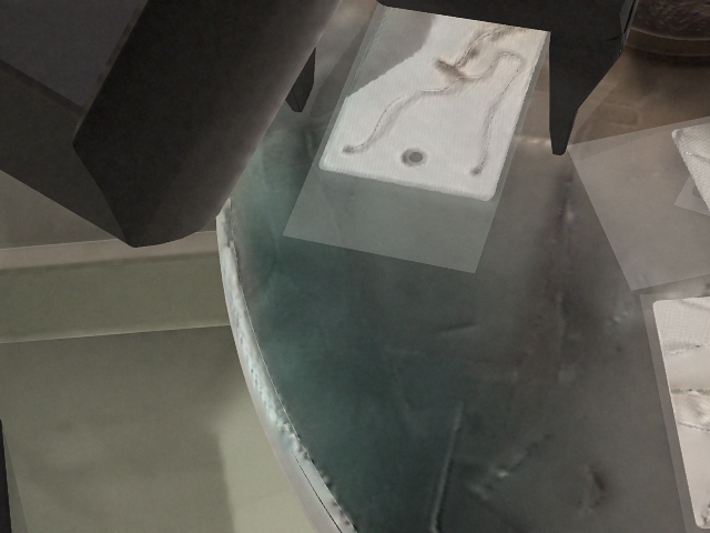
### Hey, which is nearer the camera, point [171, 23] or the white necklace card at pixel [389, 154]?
Point [171, 23].

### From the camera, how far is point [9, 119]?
249 mm.

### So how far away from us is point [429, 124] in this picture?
703 mm.

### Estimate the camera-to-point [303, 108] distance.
702 mm.

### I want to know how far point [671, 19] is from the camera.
714 mm.

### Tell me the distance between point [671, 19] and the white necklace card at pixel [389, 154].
103 mm.

